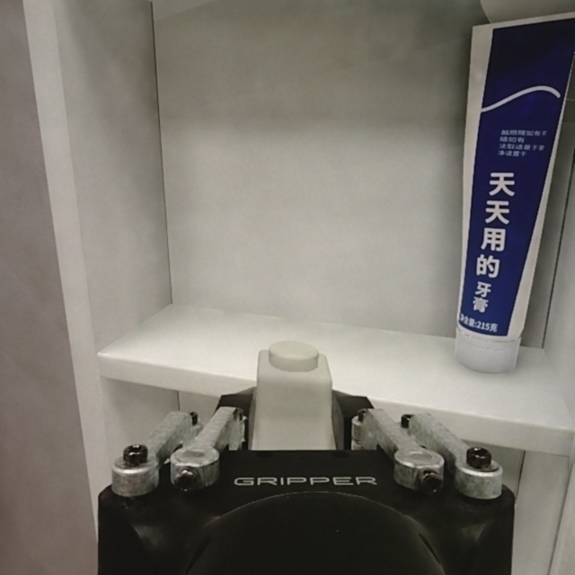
<question>What is the true 3D distance from the blue toothpaste tube at 498,218 to the surface at 364,218?
a) 8.9 cm
b) 12.7 cm</question>
<answer>a) 8.9 cm</answer>
<question>what is distance of the blue toothpaste tube at 498,218 to the camera
a) 42.9 cm
b) 26.8 cm</question>
<answer>b) 26.8 cm</answer>
<question>Which is at less depth: the surface at 440,66 or the surface at 355,317?
a) the surface at 355,317
b) the surface at 440,66</question>
<answer>b) the surface at 440,66</answer>
<question>Please tell me the depth of the surface at 294,311 as seen from the camera.
a) 36.8 cm
b) 19.1 cm</question>
<answer>a) 36.8 cm</answer>
<question>Need the farther of the surface at 218,566 and the surface at 524,507 from the camera.
a) the surface at 218,566
b) the surface at 524,507</question>
<answer>b) the surface at 524,507</answer>
<question>How much distance separates the camera from the surface at 353,112?
a) 31.6 cm
b) 18.2 cm</question>
<answer>a) 31.6 cm</answer>
<question>Can you tell how far the surface at 364,218 is from the camera?
a) 33.3 cm
b) 68.0 cm</question>
<answer>a) 33.3 cm</answer>
